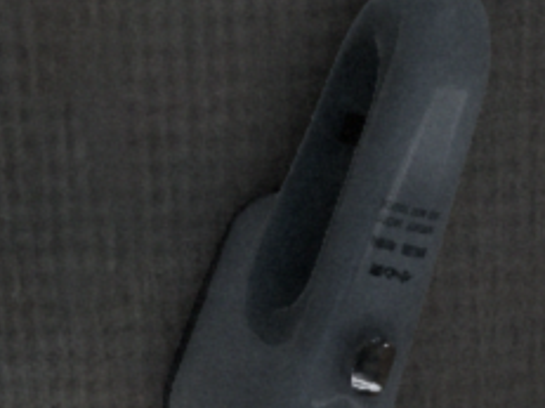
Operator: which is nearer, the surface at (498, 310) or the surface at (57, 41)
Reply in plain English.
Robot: The surface at (57, 41) sits closer.
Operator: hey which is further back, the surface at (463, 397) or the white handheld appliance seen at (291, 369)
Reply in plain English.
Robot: The surface at (463, 397) is further.
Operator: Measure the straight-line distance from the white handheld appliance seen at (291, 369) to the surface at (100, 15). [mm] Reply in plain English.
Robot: Estimated: 145 millimetres.
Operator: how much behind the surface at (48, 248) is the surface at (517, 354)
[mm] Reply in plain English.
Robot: The surface at (517, 354) is farther by 56 millimetres.
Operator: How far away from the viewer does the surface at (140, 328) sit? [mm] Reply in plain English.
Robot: It's 316 millimetres away.
